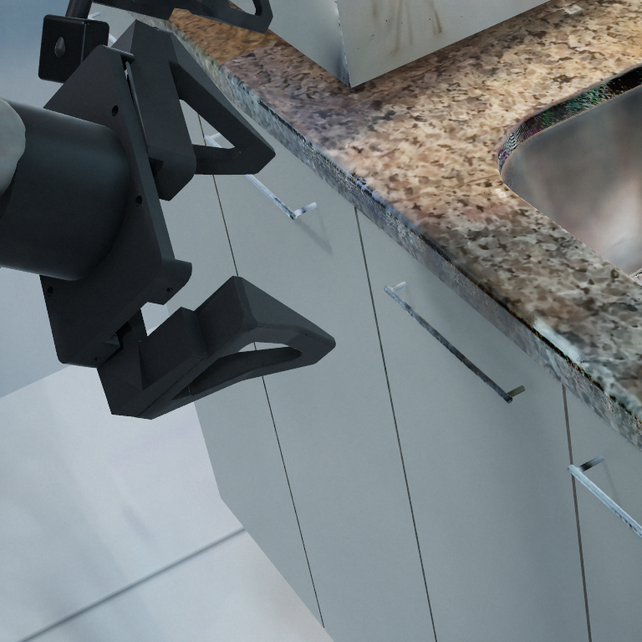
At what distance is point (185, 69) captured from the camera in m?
0.636

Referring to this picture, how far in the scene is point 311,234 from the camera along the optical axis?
1.503 m

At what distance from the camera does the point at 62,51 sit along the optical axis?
3.499 feet

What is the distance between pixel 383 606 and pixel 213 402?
419 millimetres

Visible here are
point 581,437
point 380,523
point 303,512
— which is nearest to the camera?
point 581,437

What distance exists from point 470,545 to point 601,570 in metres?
0.250

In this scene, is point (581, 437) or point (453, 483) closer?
point (581, 437)

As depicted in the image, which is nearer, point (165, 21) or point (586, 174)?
point (586, 174)

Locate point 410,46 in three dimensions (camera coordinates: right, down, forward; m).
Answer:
(0.074, -0.226, 1.395)

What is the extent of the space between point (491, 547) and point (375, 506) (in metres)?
0.266

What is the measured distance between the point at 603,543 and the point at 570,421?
10.2cm

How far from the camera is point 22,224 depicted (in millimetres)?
563

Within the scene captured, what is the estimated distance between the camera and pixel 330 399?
1664mm

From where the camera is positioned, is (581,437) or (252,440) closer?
(581,437)

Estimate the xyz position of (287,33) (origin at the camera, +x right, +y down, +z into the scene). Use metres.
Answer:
(-0.029, -0.247, 1.454)

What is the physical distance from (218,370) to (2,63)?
1.934 metres

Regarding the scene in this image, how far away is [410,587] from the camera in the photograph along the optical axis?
1692 millimetres

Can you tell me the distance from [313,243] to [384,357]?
125mm

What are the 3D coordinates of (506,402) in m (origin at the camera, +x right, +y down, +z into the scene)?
(0.138, 0.061, 1.265)

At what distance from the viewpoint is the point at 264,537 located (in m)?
2.188

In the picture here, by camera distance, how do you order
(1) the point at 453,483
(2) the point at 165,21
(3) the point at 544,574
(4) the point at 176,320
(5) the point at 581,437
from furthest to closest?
(2) the point at 165,21
(1) the point at 453,483
(3) the point at 544,574
(5) the point at 581,437
(4) the point at 176,320

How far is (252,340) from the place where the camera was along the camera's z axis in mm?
591

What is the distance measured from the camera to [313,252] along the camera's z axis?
59.88 inches
